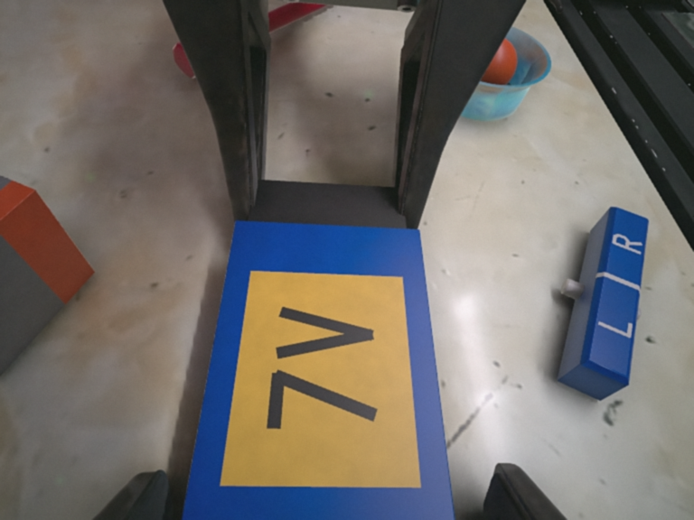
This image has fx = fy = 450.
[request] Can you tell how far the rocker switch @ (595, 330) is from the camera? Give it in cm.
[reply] Somewhere near 11.6cm.
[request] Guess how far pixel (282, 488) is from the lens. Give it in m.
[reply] Maybe 0.084m.
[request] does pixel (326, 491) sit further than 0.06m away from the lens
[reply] yes
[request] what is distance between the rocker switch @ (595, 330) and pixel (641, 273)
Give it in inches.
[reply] approx 1.1in
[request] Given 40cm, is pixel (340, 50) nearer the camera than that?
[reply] yes
